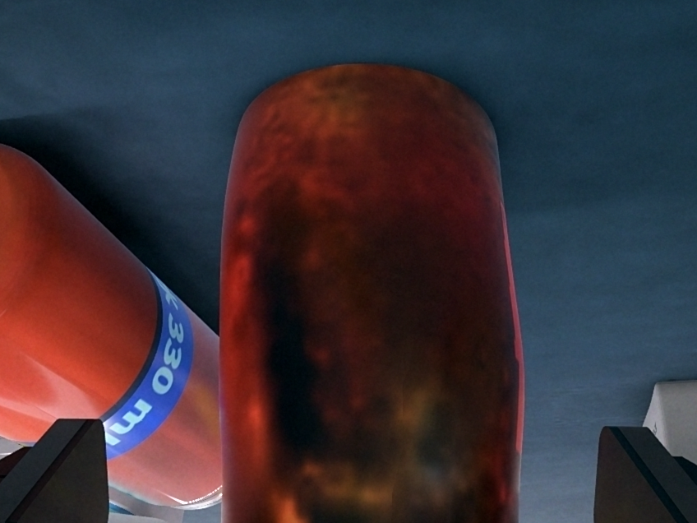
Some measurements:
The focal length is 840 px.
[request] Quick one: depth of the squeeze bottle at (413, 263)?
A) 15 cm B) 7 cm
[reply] A
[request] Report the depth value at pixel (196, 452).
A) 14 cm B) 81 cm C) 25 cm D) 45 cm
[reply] C
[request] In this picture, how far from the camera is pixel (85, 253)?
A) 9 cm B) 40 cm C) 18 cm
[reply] C
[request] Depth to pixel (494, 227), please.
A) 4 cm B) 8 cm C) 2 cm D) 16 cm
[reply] D
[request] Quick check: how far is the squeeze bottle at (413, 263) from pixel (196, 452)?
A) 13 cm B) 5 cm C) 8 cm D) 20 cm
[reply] A
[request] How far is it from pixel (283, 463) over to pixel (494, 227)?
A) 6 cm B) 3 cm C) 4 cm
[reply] A
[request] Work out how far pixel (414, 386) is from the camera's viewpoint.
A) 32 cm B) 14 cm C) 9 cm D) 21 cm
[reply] B
